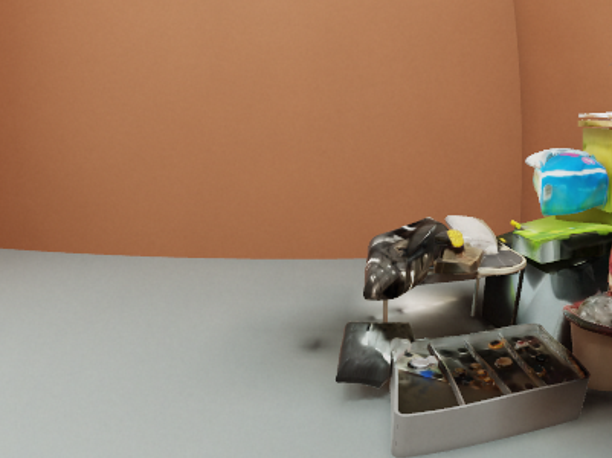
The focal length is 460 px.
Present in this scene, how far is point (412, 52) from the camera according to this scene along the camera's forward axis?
1.746 m

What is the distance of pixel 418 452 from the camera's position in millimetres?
752

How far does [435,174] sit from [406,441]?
4.302 ft

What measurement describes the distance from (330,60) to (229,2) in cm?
51.4

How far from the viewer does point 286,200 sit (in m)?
1.957

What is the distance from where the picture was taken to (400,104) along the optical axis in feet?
5.916

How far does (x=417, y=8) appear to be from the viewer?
1698mm

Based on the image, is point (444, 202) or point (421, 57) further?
point (444, 202)

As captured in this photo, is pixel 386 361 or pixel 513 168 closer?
pixel 386 361

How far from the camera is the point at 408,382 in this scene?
2.834 ft

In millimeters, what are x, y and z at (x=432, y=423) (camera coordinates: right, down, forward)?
(222, 344, 737)

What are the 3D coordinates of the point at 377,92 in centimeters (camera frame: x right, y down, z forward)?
(29.7, -55.5, 180.3)

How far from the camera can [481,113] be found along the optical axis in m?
1.768

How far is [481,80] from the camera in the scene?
1735 mm

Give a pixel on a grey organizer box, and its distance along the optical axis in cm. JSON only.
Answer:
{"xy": [518, 367], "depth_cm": 85.8}

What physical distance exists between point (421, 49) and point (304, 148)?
64.6 cm

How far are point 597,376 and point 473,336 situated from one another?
12.10 inches

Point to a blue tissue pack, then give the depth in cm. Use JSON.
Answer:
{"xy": [559, 171], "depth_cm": 98.2}

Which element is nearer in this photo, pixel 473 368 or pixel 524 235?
pixel 473 368
